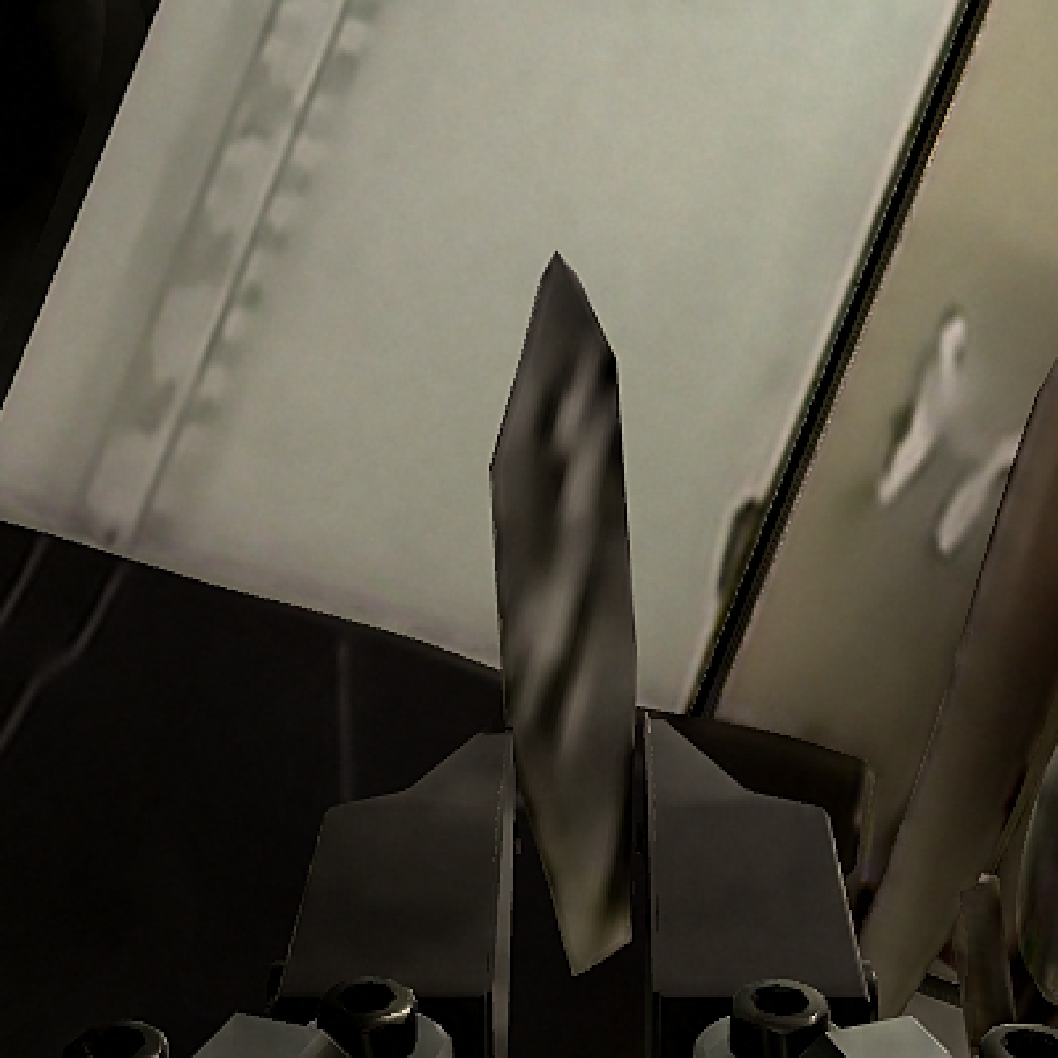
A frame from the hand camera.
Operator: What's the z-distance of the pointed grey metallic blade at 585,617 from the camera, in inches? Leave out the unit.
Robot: 6.5
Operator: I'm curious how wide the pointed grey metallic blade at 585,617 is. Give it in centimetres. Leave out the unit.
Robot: 1.2
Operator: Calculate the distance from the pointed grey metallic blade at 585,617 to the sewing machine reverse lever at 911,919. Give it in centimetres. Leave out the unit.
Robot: 9.2
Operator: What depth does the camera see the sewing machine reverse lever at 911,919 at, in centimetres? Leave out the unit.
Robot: 23.8
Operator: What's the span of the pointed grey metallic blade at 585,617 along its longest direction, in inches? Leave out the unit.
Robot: 2.3
